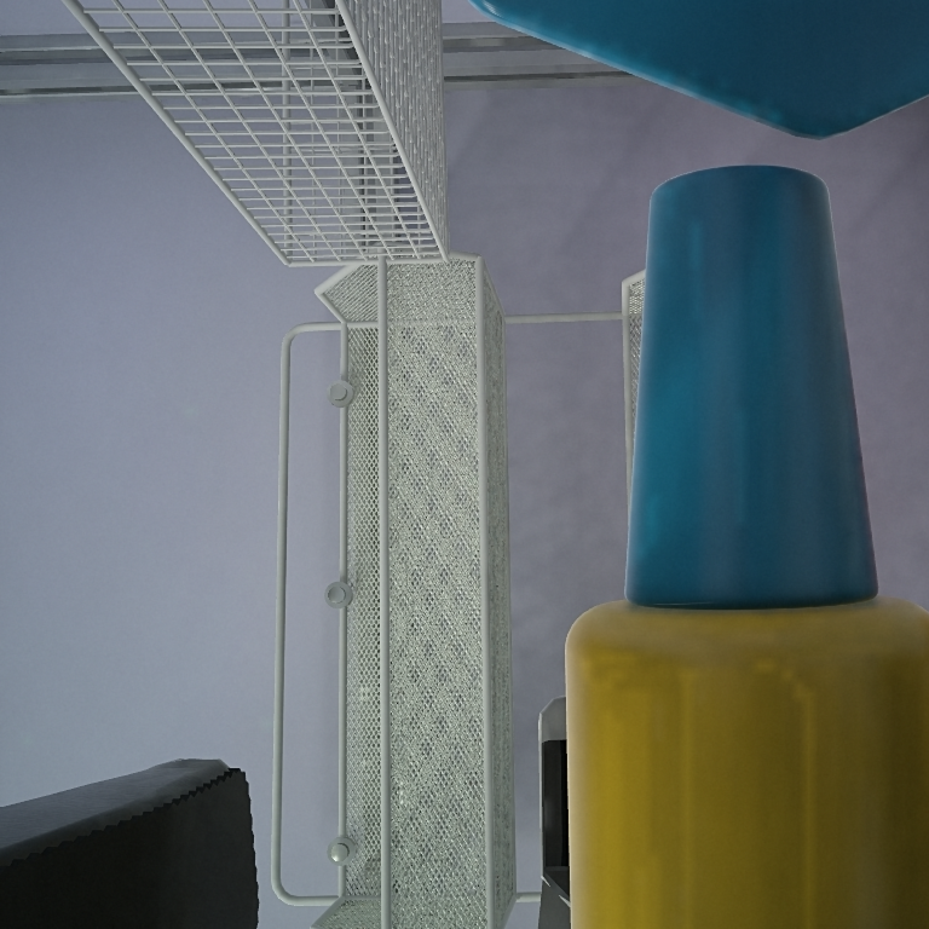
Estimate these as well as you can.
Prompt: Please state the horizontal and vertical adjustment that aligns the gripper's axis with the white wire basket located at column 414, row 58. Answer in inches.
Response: 3.4 in left; 3.3 in up

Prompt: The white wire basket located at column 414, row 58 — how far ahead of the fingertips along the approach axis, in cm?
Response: 42.7 cm

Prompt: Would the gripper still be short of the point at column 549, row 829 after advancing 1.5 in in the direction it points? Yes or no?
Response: yes

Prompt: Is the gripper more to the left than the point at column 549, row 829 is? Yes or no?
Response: no

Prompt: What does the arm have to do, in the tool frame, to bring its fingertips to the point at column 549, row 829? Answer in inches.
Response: 0.6 in left; 2.2 in down; 3.5 in forward

